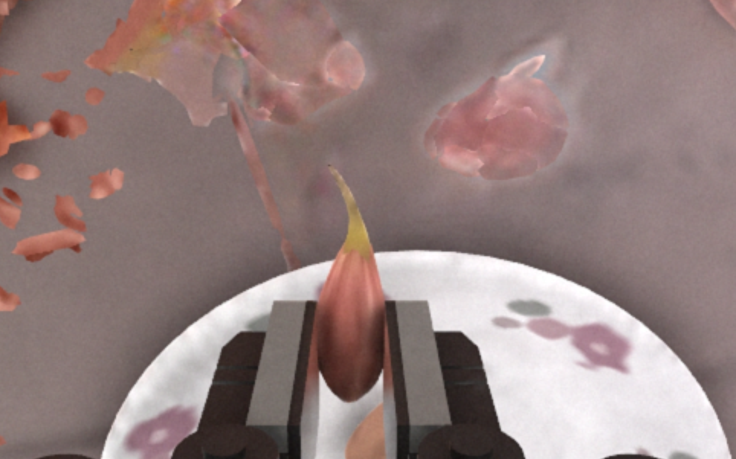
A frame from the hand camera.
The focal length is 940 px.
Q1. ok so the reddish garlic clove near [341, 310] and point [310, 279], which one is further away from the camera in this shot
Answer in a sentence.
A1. Out of the reddish garlic clove near [341, 310] and point [310, 279], the one further from the camera is point [310, 279].

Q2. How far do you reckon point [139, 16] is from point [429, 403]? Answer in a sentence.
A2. The straight-line distance between point [139, 16] and point [429, 403] is 122mm.

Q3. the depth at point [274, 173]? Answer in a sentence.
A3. In camera coordinates, point [274, 173] has a depth of 219mm.

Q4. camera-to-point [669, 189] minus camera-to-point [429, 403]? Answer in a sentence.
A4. Point [669, 189] is farther from the camera than point [429, 403] by 101mm.

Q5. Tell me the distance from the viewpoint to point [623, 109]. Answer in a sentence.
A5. The distance from the camera to point [623, 109] is 212mm.

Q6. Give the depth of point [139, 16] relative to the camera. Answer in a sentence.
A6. From the lens, point [139, 16] is about 202mm away.

